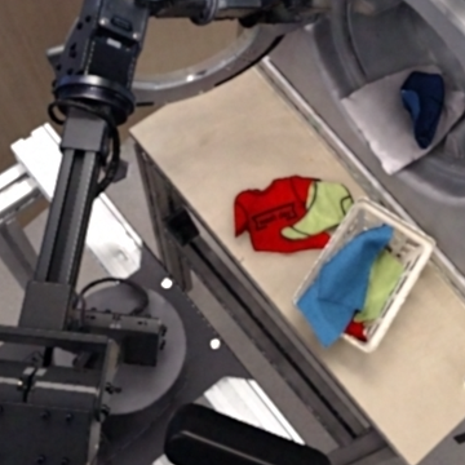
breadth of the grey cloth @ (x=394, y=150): 11.6 cm.
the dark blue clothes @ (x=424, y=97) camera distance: 95.1 cm.
